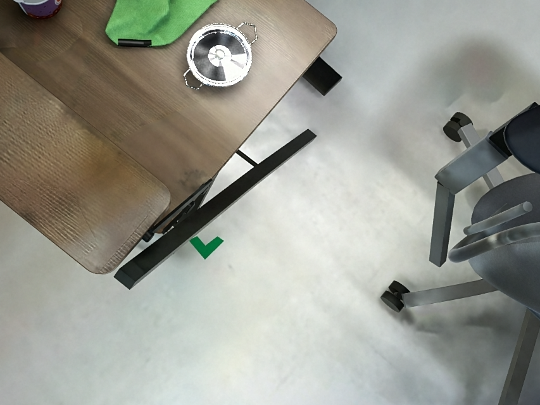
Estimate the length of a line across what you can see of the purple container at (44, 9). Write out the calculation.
Physical size ≈ 5.3 cm
Opposite edges: (24, 11), (60, 8)
Apparent size = √((60 - 24)² + (11 - 8)²) = 36 px
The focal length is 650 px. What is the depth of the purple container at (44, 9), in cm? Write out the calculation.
Depth = focal length × physical size / apparent size = 650 × 5.3 / 36 = 95.7 cm
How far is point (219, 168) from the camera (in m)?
1.001
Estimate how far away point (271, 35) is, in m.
1.055
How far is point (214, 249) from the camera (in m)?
1.673
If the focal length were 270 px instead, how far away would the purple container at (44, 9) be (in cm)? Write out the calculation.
Depth = focal length × physical size / apparent size = 270 × 5.3 / 36 = 39.8 cm
